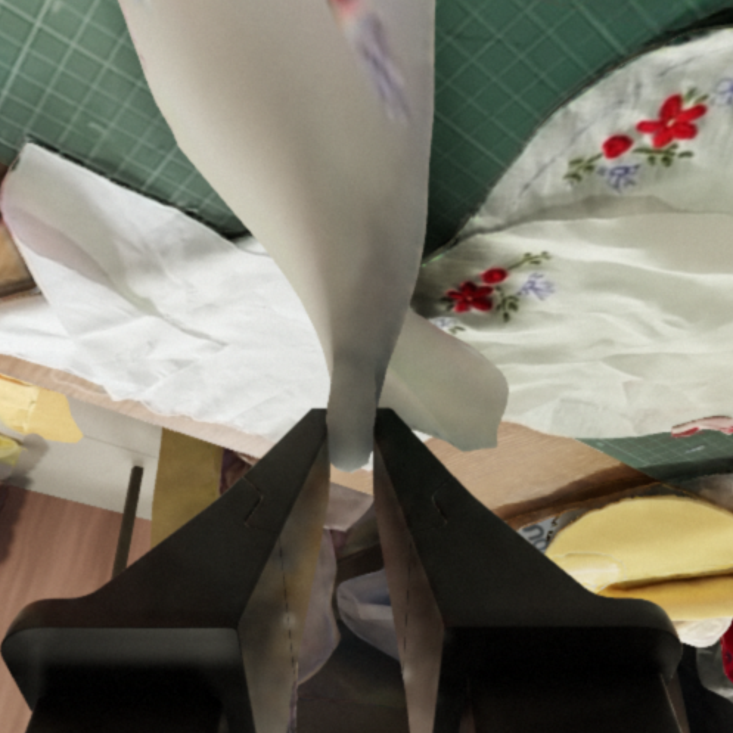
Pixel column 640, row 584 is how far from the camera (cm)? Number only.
52.0

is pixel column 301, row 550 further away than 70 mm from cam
yes

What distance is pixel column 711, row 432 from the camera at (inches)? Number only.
16.5

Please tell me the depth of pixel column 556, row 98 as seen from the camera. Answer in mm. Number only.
222

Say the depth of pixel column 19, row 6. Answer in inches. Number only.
7.7

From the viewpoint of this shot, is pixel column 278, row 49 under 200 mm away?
yes

